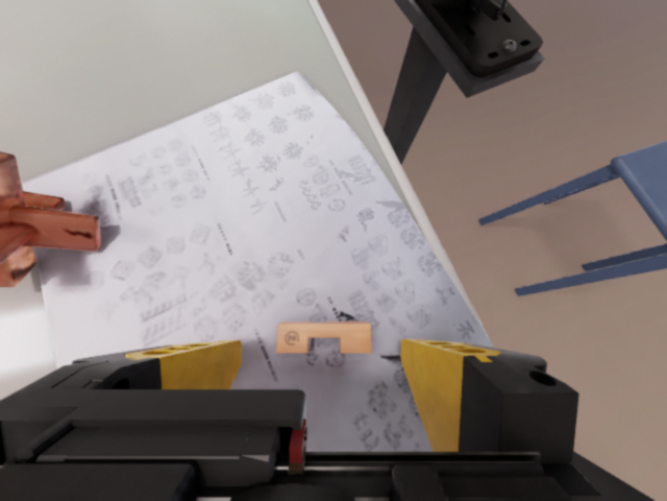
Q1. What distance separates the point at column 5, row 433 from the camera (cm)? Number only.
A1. 5.0

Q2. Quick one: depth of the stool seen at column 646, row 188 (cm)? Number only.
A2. 49.4

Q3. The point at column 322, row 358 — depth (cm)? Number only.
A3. 15.7

